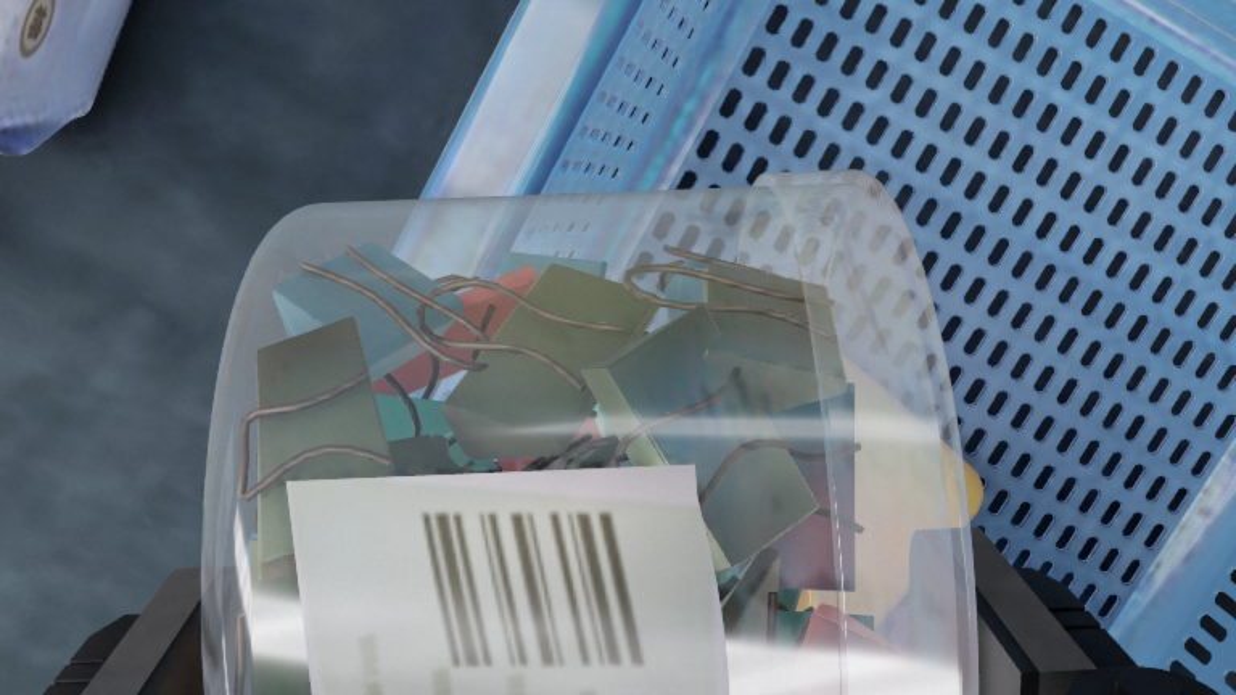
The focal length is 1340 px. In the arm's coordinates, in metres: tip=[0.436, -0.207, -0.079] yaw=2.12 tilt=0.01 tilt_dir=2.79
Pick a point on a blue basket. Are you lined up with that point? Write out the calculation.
Blue basket: pixel (536, 116)
Going straight down, the gripper lands at: (583, 607)
Offset right in the picture ≈ -0.003 m
Offset up in the picture ≈ 0.050 m
Picture right, in the arm's axes = (cos(yaw), sin(yaw)) = (cos(2.12), sin(2.12)) = (-0.522, 0.853)
Picture up, in the arm's axes = (-sin(yaw), cos(yaw)) = (-0.853, -0.522)
Move = offset right * picture right + offset up * picture up = -0.003 * (-0.522, 0.853) + 0.050 * (-0.853, -0.522) = (-0.041, -0.029) m
New position = tip + move = (0.436, -0.207) + (-0.041, -0.029) = (0.395, -0.236) m
Distance to move = sqrt((-0.041)^2 + (-0.029)^2) = 0.050 m
Lined up (within 0.02 m)? 0.050 >= 0.02, so no
